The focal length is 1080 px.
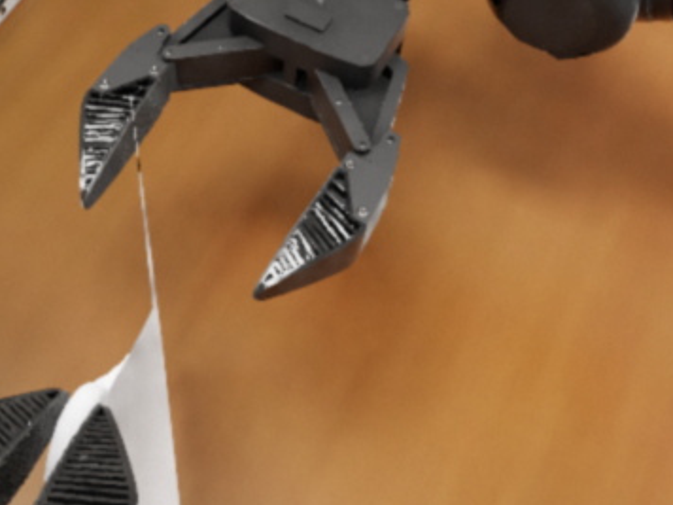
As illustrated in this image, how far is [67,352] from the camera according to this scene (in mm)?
618

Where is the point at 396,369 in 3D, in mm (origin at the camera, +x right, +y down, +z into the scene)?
(34, 69, 640)

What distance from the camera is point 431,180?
2.347 feet

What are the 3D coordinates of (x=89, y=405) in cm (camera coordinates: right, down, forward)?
(-7.8, 4.9, 33.6)

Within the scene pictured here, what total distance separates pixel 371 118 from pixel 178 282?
0.198 metres

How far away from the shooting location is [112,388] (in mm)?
368

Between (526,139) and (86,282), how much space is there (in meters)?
0.308

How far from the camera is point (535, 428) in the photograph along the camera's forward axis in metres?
0.632

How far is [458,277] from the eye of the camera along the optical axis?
2.229ft

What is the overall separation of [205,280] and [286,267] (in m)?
0.200

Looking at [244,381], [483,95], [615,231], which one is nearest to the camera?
[244,381]

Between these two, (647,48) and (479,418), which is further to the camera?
(647,48)

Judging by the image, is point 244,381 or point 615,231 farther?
point 615,231

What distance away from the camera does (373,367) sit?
639 mm

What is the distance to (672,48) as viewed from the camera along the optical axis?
0.800 meters

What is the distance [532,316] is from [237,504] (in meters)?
0.215

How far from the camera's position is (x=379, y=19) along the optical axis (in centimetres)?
51.0

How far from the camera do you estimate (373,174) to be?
486mm

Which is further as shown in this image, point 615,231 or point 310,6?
point 615,231

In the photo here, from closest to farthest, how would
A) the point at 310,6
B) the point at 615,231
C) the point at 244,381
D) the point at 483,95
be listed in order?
the point at 310,6 < the point at 244,381 < the point at 615,231 < the point at 483,95

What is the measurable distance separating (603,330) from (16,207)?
36.9 cm

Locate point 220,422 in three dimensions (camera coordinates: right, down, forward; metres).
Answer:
(-0.066, 0.097, 0.608)

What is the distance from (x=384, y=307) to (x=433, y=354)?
0.041m
